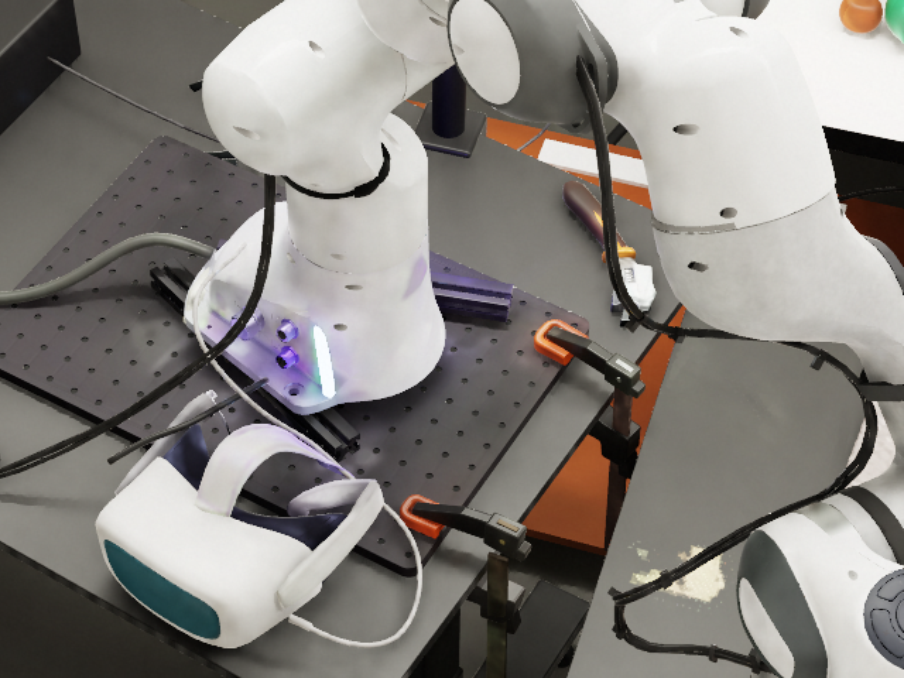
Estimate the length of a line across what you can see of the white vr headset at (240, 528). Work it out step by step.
True size ~ 18.0 cm
Endpoints: (144, 454), (320, 590)
Size in the image = sqrt((320 - 144)**2 + (590 - 454)**2) = 222 px
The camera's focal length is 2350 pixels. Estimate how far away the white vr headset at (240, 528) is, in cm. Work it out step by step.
Depth = focal length * true size / size in the image = 2350 * 18.0 / 222 = 190.5 cm
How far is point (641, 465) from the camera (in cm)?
195.9
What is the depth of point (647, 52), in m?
1.375
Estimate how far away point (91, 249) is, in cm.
209.7
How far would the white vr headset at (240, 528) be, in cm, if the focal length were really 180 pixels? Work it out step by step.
Depth = focal length * true size / size in the image = 180 * 18.0 / 222 = 14.6 cm
